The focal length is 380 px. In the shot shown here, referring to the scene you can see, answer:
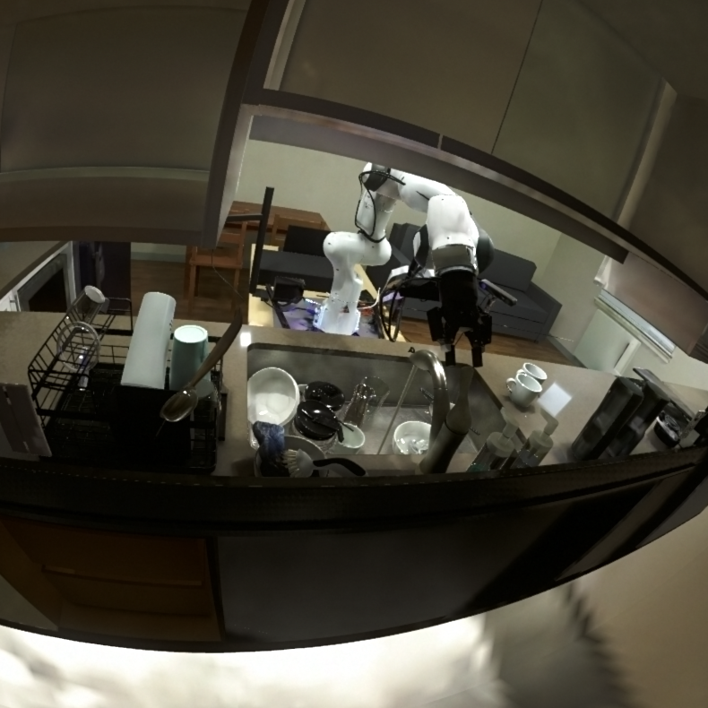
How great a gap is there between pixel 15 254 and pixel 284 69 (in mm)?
1466

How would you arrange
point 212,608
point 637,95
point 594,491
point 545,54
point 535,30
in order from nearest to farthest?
point 535,30 → point 545,54 → point 637,95 → point 594,491 → point 212,608

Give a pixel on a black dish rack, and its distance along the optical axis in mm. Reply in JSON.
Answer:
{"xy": [82, 444], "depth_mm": 538}

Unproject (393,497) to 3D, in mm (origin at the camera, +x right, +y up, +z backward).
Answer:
(65, -232, -580)

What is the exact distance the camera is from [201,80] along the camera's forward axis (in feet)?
1.455

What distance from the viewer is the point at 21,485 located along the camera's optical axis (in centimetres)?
38.8

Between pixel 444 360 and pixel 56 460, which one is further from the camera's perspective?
pixel 444 360

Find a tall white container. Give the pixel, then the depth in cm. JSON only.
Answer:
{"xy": [152, 317], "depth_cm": 65.1}

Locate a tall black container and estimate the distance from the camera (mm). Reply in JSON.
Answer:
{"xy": [601, 420], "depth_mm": 857}

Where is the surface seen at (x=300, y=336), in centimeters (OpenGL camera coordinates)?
(-15.3, 5.1, -108.1)

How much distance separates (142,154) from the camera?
1.584 ft

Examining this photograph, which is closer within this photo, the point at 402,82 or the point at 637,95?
the point at 402,82

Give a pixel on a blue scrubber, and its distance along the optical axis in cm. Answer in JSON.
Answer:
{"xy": [272, 457], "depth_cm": 59.6}

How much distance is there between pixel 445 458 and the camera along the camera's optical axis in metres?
0.685

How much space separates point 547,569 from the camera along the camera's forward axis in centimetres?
124.0

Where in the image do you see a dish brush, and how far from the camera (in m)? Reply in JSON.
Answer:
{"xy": [342, 466], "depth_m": 0.620}

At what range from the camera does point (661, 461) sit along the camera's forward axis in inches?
35.50

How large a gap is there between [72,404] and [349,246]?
967mm

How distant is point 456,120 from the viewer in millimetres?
562

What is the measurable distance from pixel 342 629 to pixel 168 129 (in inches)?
54.82

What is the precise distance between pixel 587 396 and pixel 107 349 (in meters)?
1.612

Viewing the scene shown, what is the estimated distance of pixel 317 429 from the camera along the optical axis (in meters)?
0.758
